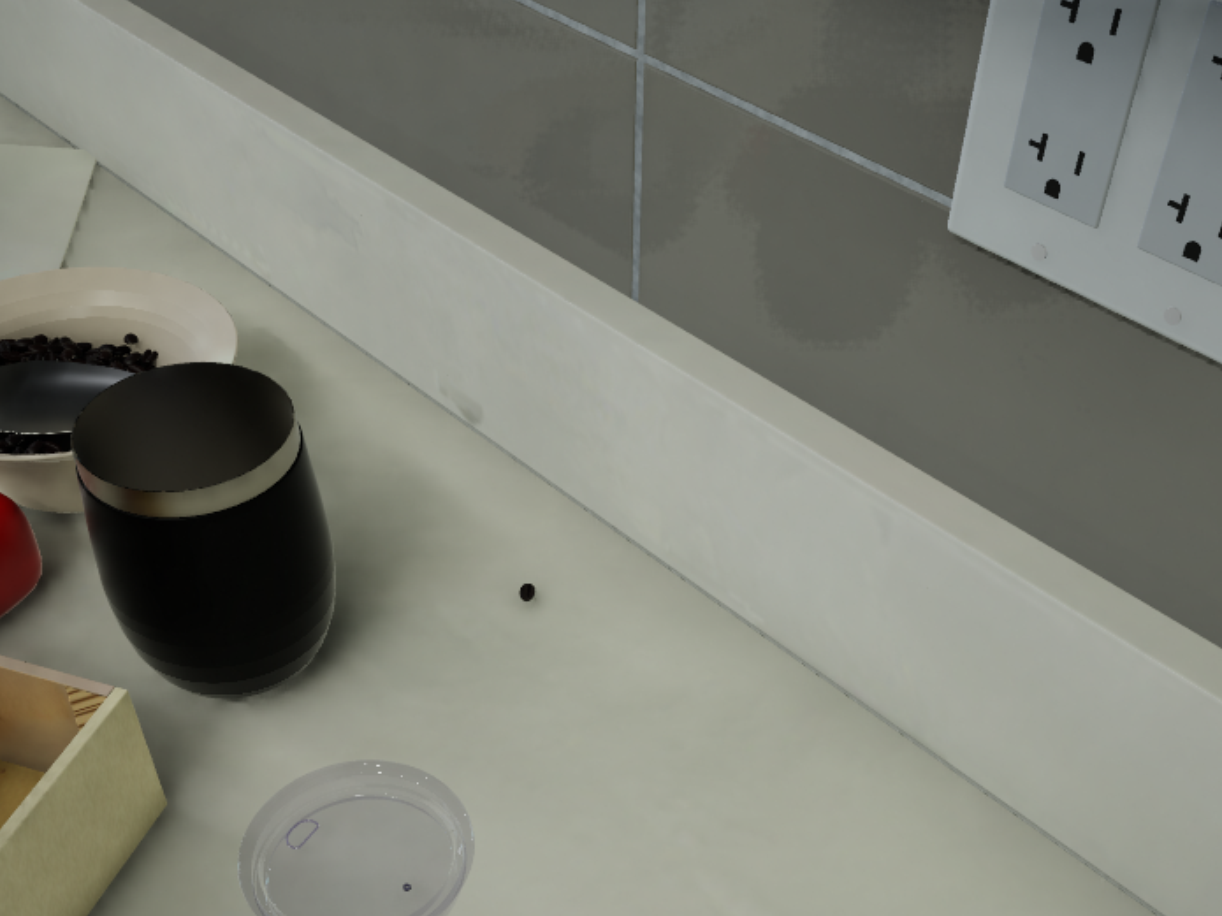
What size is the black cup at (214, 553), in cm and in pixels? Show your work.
Real size: about 12.8 cm
Endpoints: (167, 365), (250, 696)
Size in the image = sqrt((250 - 167)^2 + (696 - 365)^2) = 341 px
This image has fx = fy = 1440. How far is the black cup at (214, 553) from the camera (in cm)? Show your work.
Distance from the camera = focal length * real size / size in the image = 1440 * 12.8 / 341 = 54.1 cm
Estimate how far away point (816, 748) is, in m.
0.563
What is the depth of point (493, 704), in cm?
57.3
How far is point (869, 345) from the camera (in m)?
0.507
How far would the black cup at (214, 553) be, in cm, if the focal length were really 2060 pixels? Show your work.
Distance from the camera = focal length * real size / size in the image = 2060 * 12.8 / 341 = 77.3 cm
